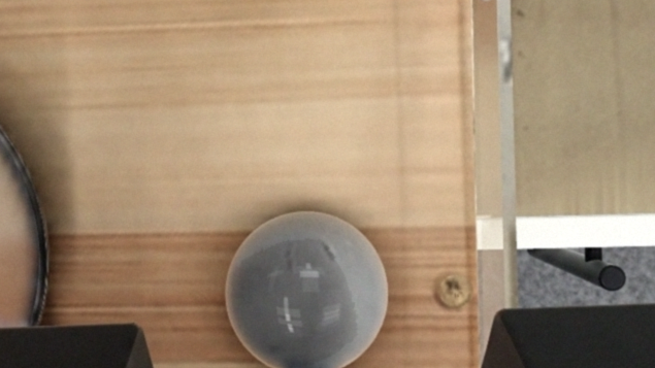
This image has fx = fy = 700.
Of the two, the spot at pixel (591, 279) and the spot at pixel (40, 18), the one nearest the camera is the spot at pixel (40, 18).
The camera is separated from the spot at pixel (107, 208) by 16.3 cm.
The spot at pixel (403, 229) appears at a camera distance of 16.2 cm.
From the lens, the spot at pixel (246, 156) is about 16.2 cm away.
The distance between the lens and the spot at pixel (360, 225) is 16.2 cm.
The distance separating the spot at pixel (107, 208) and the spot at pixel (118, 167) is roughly 1.0 cm.
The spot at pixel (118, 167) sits 16.3 cm from the camera.
